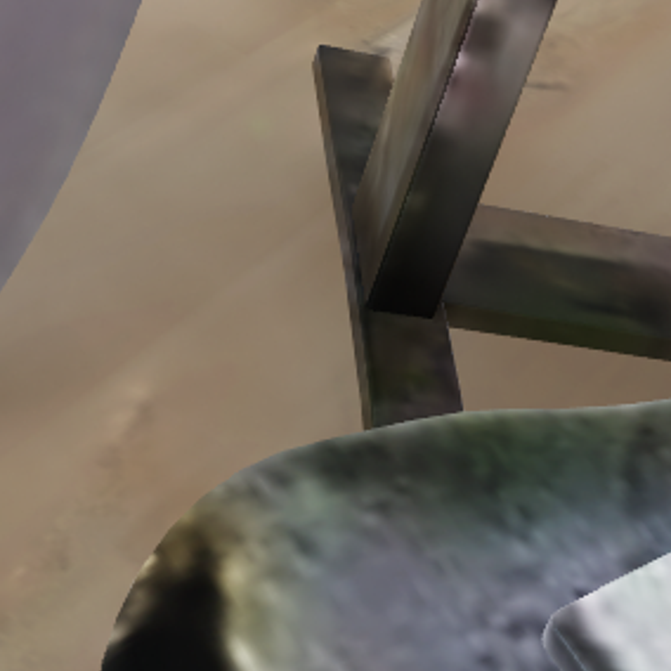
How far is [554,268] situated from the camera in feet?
4.716

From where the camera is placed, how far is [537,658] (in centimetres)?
61.4

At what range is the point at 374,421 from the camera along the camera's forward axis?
4.063 feet

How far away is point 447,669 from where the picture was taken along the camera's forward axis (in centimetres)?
59.4

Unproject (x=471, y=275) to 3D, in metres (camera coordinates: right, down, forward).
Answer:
(0.109, -0.048, 1.399)

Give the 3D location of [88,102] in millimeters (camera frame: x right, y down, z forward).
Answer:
(-72, -68, 519)

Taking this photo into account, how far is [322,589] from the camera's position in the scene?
23.61 inches

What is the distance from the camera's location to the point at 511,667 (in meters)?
0.606

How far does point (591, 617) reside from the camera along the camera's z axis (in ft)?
1.981

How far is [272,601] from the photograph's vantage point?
23.23 inches

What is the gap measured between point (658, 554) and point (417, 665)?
0.133m

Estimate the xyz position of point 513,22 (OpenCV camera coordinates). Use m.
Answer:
(0.120, -0.210, 1.171)

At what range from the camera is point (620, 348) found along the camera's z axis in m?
1.409
